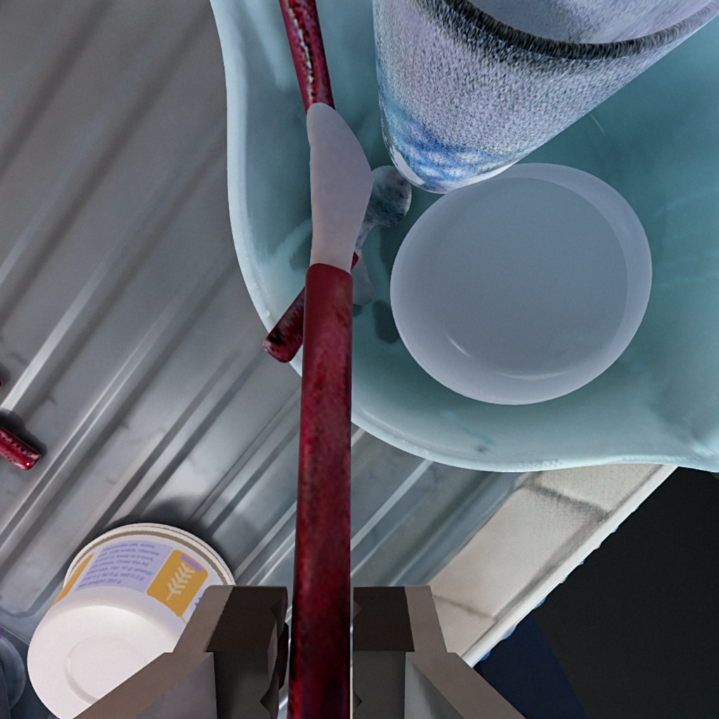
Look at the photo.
<question>What planar move lines the claw up with the translucent bowl located at (486, 251), no forward motion?
a: left by 2.4 inches; down by 3.2 inches b: right by 2.4 inches; down by 3.2 inches c: left by 2.4 inches; up by 3.2 inches d: right by 2.4 inches; up by 3.2 inches</question>
<answer>d</answer>
<question>Report the distance the translucent bowl located at (486, 251) lies ahead of the fingertips along the gripper's heading.
a: 7.7 inches b: 4.2 inches</question>
<answer>b</answer>
